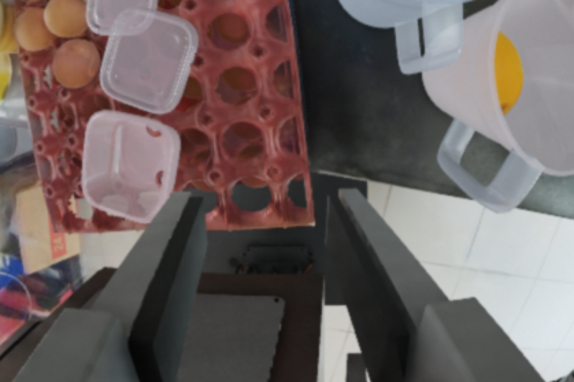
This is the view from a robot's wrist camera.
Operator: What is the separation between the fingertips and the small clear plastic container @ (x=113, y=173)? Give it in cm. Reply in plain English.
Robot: Straight-line range from the fingertips to the small clear plastic container @ (x=113, y=173): 26.1 cm.
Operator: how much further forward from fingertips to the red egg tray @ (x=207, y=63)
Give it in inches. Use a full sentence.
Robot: Looking down the gripper's axis, the fingertips are behind the red egg tray @ (x=207, y=63) by 8.4 in.
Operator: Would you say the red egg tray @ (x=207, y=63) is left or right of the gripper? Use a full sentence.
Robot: Measured against the claw, the red egg tray @ (x=207, y=63) lies left.
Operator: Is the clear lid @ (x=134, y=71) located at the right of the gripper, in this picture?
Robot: nope
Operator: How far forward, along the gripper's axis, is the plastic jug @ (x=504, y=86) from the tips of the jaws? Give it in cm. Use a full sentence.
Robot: The forward offset of the plastic jug @ (x=504, y=86) from the gripper's fingertips along the gripper's pointing direction is 26.0 cm.
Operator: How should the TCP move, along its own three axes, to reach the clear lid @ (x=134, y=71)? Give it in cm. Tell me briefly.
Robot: Shift 10.4 cm left, 2.8 cm up and 22.4 cm forward.
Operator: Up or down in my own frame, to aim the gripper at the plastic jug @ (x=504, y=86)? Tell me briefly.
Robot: Go up.
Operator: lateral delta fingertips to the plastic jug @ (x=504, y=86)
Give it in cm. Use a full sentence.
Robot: The side-to-side move that centers the gripper on the plastic jug @ (x=504, y=86) is 26.1 cm right.
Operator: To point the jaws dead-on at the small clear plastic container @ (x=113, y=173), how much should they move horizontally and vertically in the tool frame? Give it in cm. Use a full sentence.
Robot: It's 13.0 cm left and 5.9 cm down in the gripper's frame.
